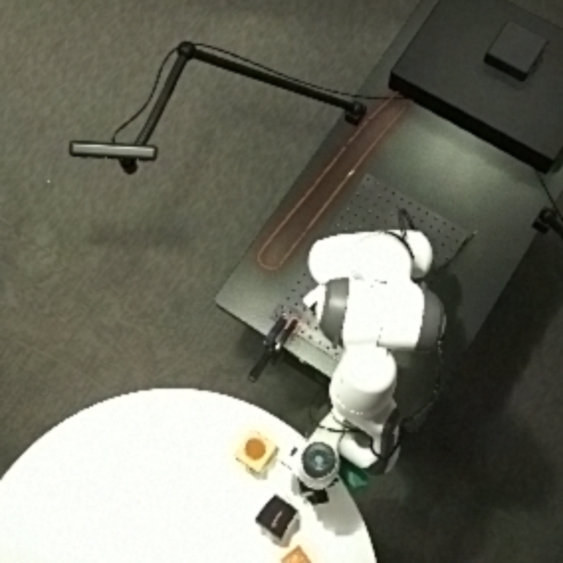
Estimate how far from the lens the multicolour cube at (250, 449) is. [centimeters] Roughly 200 cm
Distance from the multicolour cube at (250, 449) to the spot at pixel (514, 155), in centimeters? Roughly 101 cm
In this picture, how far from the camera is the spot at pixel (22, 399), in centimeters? Roughly 289 cm
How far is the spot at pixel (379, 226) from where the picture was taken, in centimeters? Roughly 216 cm
